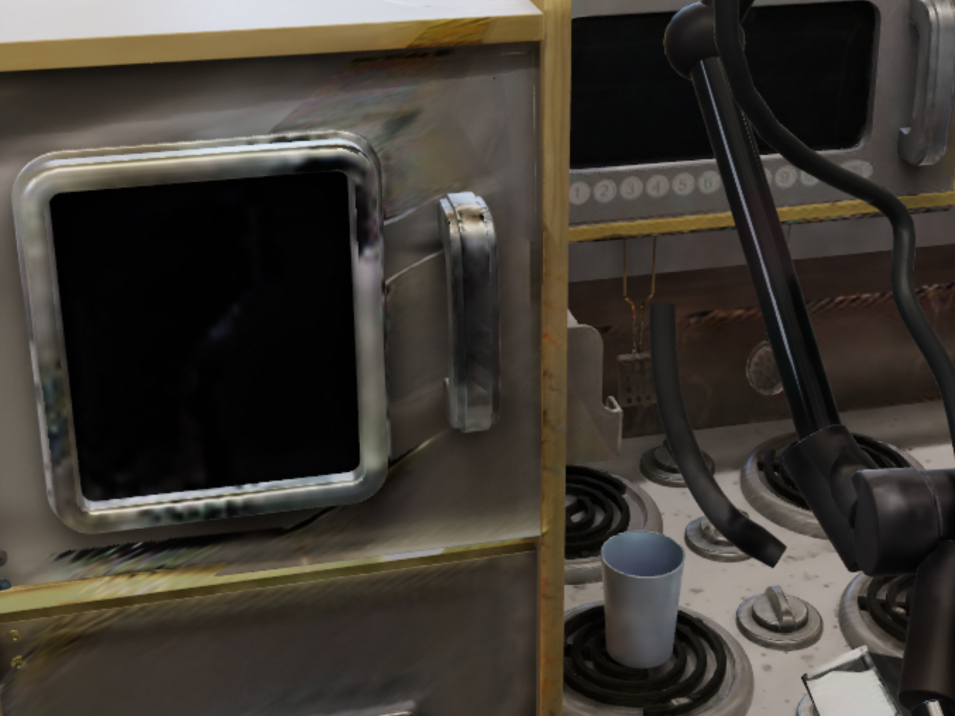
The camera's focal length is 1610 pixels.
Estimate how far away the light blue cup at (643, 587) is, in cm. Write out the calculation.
Actual span ≈ 7.8 cm
Edge pixels: (643, 530), (643, 669)
Span in pixels = 669 - 530 = 139 px
Distance from the camera = focal length · actual span / span in pixels = 1610 · 7.8 / 139 = 90.3 cm
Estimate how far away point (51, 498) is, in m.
0.71
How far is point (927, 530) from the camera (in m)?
0.46
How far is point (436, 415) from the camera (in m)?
0.73
